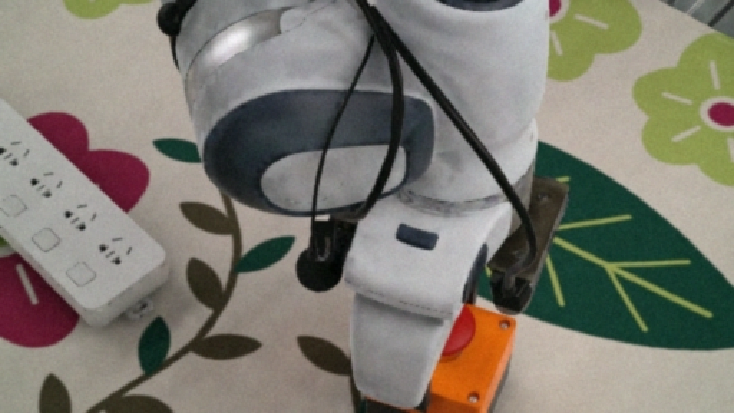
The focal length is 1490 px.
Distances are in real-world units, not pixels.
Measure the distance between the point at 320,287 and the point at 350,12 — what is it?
0.175 metres

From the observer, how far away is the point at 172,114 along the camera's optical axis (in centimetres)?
116.9

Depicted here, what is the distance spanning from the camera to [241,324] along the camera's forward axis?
104.1 cm

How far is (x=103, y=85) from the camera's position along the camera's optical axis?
1190 millimetres

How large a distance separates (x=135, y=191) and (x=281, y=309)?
0.517ft

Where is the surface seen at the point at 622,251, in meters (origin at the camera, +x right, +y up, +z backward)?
(0.184, -0.033, -1.075)

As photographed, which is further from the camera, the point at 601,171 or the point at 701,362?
the point at 601,171

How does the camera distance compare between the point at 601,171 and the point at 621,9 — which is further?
the point at 621,9

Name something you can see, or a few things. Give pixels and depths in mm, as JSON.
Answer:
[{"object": "white power strip", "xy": [53, 210], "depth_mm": 1075}]

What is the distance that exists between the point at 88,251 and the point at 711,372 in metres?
0.439

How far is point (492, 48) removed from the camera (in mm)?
683

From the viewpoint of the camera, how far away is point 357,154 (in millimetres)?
695

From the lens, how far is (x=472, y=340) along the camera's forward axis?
95.1cm

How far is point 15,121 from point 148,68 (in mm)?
124

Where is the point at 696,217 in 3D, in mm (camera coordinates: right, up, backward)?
(241, -8, -1093)

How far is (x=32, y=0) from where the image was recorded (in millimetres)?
1251

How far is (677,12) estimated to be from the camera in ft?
3.937

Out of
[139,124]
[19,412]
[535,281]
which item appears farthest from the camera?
[139,124]
